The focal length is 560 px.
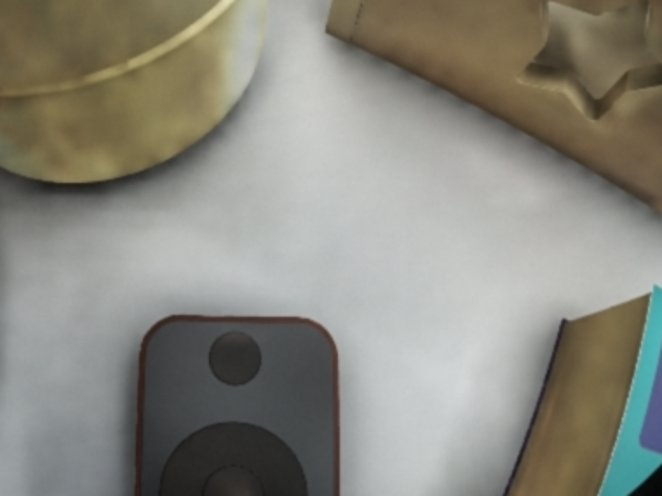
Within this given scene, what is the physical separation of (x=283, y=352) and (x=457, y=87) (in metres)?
0.09

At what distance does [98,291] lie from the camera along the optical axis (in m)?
0.13

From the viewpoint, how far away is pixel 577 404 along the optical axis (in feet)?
0.40

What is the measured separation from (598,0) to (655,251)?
0.09 m

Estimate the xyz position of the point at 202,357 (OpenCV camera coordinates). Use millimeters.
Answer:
(-28, 25, 121)

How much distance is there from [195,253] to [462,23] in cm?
8.9

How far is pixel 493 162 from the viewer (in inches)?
6.20

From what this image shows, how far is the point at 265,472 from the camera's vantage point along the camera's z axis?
11.6cm

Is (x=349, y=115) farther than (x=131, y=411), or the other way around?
(x=349, y=115)

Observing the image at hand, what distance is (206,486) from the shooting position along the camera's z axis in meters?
0.11

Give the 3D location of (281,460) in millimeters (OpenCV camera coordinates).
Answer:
(-10, 47, 118)

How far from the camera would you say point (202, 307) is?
0.13 meters

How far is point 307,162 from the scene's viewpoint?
0.486 ft

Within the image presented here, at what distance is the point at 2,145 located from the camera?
0.11 m

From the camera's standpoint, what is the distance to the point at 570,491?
10.6 cm

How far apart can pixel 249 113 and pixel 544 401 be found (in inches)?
4.36

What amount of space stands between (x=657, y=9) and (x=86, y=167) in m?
0.14

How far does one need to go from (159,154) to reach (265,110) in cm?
3.5

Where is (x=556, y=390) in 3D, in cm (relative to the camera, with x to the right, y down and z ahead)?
(5.8, 3.7, 13.4)
